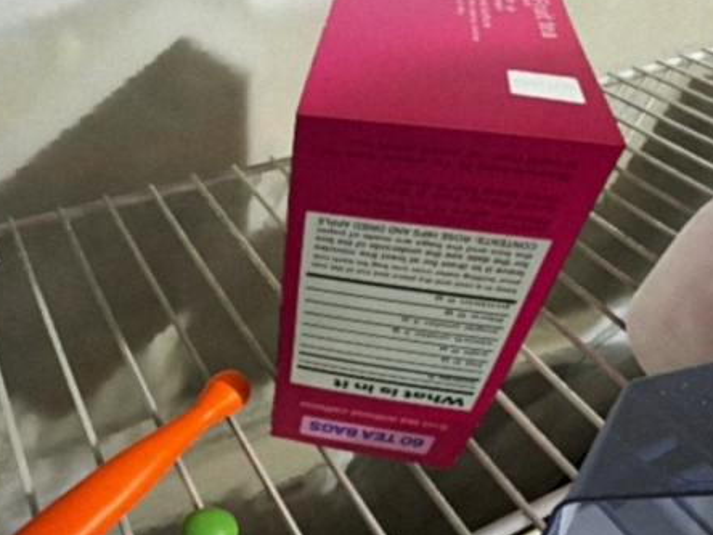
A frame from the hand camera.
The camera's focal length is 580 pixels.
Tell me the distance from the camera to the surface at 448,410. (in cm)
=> 18.8
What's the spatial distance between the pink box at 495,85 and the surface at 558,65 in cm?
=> 2.2
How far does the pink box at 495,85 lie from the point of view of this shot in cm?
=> 15.1
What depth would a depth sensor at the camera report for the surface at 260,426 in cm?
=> 59.8
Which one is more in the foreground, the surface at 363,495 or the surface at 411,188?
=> surface at 411,188
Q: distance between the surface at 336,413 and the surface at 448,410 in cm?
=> 3.6
